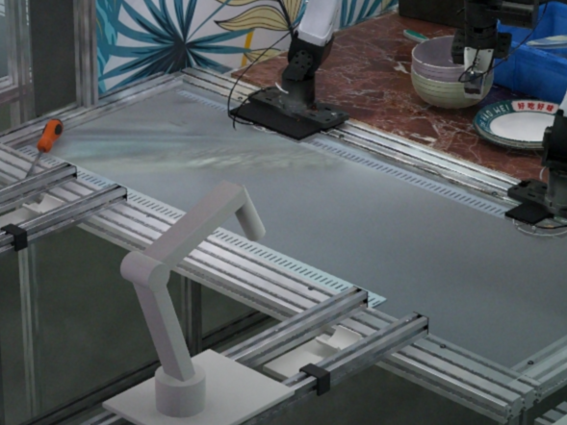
### please estimate depth for the orange screwdriver at 45,146
Use m. Round it.
3.8 meters

### please estimate depth for the point at 338,345
Use m. Round it.
3.2 meters

### If you stretched a string from the point at 372,119 straight to the orange screwdriver at 45,146, how long would it be? Use m. Round it.
0.6 meters

### Depth reading at the point at 399,59? Use m. Round it.
4.3 meters

### farther from camera: the point at 196,215 than the point at 372,119?
no

### What is the distance between the point at 338,345 and the point at 196,215, measured point to point? Use m. Round it.
0.4 meters

